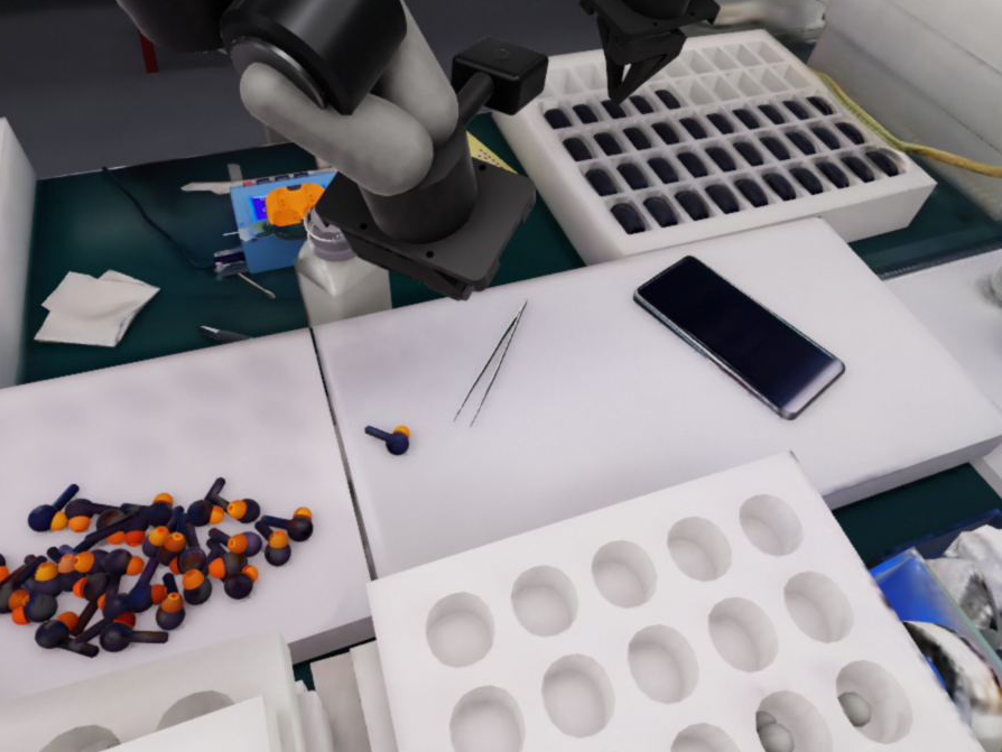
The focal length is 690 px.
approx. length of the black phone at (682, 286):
16.2 cm
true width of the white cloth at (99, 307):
8.5 cm
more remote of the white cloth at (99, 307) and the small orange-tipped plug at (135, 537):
the white cloth
